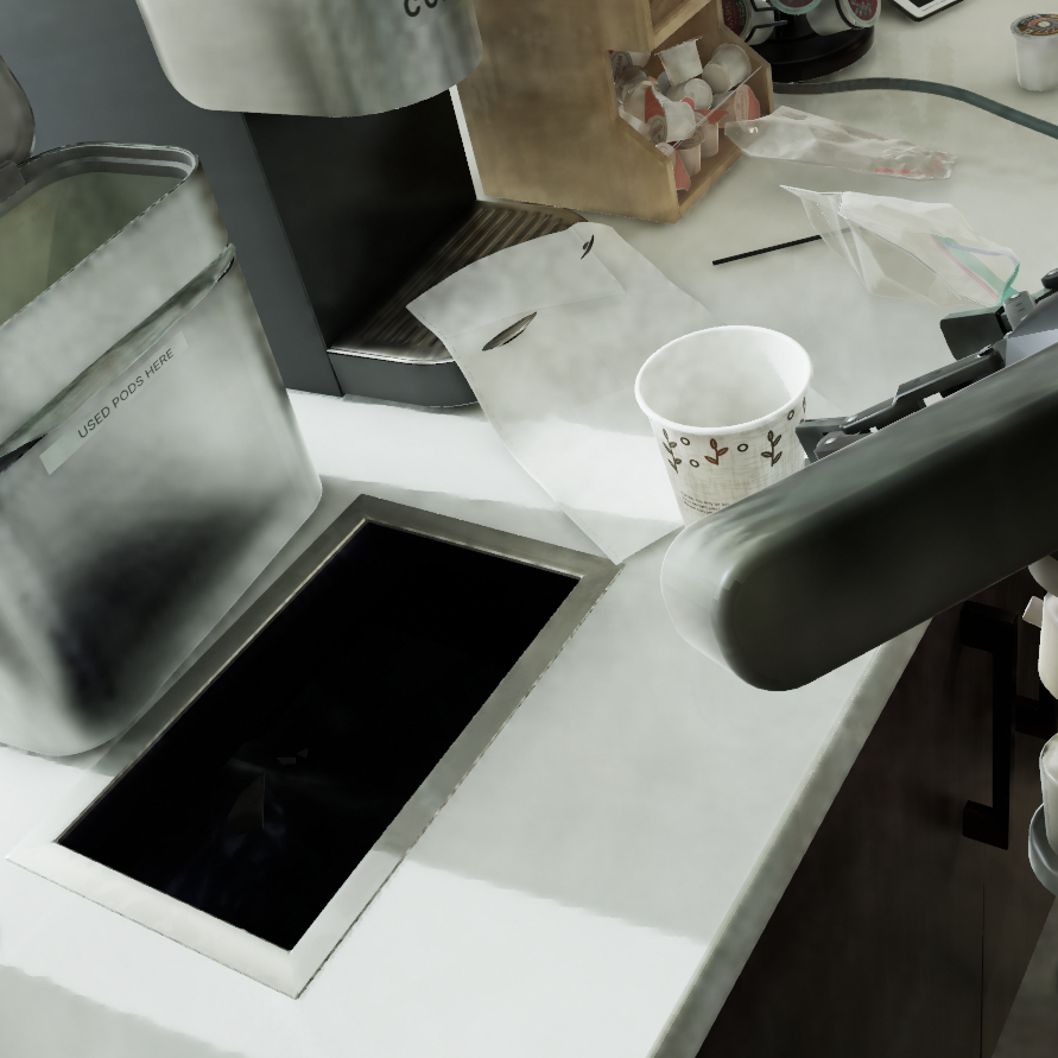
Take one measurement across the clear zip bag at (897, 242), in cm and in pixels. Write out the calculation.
True size ~ 6.4 cm
Endpoints: (891, 297), (903, 199)
Size in pixels = sqrt((903 - 891)**2 + (297 - 199)**2) = 99 px
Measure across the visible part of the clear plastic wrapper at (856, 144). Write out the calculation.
True size ~ 17.4 cm
Endpoints: (724, 126), (955, 158)
Size in pixels = sqrt((955 - 724)**2 + (158 - 126)**2) = 233 px
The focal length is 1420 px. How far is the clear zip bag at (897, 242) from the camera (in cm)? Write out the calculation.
Depth = focal length * true size / size in pixels = 1420 * 6.4 / 99 = 91.8 cm
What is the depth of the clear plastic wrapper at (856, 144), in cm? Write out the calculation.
Depth = focal length * true size / size in pixels = 1420 * 17.4 / 233 = 106.0 cm
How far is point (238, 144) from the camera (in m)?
0.829
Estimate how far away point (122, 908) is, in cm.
65.5
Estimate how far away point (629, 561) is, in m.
0.782
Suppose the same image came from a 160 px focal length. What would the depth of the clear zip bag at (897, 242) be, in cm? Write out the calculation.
Depth = focal length * true size / size in pixels = 160 * 6.4 / 99 = 10.3 cm
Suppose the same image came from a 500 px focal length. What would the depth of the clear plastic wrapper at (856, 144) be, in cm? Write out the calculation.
Depth = focal length * true size / size in pixels = 500 * 17.4 / 233 = 37.3 cm
